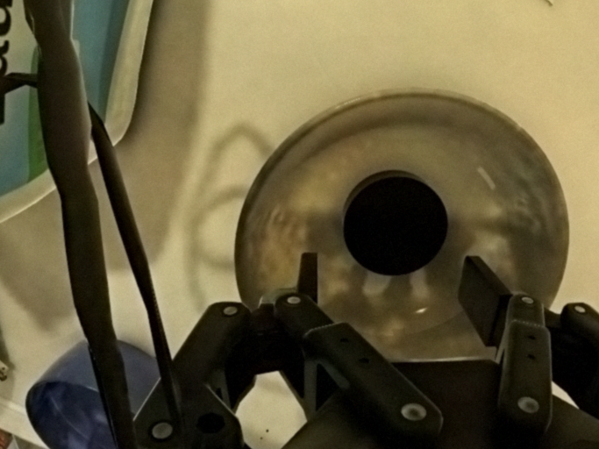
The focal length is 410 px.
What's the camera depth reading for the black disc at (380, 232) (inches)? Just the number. 7.2
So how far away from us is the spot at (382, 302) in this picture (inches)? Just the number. 8.1
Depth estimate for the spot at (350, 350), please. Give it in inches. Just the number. 3.4
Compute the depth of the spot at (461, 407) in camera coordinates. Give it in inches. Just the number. 3.0
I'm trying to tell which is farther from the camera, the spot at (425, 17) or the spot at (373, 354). spot at (425, 17)
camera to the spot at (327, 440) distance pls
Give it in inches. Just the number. 2.8
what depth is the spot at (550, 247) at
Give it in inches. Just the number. 6.1
